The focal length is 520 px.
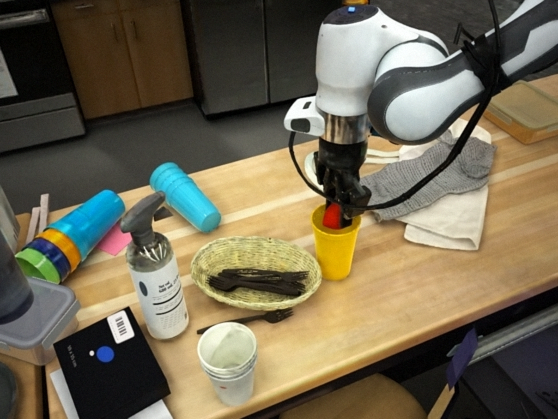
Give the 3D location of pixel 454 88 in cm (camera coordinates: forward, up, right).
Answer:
(58.4, 13.5, 19.6)

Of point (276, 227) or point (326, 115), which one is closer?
point (326, 115)

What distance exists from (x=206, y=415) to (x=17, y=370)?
324mm

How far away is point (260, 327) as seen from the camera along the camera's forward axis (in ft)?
2.896

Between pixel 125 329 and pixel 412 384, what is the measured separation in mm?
1335

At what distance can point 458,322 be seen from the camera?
89.7cm

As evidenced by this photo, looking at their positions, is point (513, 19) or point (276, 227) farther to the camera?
point (276, 227)

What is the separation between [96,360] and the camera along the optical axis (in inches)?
30.65

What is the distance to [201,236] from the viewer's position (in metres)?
1.058

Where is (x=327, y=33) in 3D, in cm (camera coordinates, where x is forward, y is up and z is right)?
(66.5, 22.5, 6.1)

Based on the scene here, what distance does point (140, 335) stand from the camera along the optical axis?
0.809 metres

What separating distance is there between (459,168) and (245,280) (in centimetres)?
56.1

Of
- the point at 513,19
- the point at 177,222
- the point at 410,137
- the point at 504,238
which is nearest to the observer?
the point at 513,19

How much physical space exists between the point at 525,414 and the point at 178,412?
0.549 meters

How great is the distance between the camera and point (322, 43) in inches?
26.67

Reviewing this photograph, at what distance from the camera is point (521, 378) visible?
0.901 metres

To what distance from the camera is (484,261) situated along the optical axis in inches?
38.40
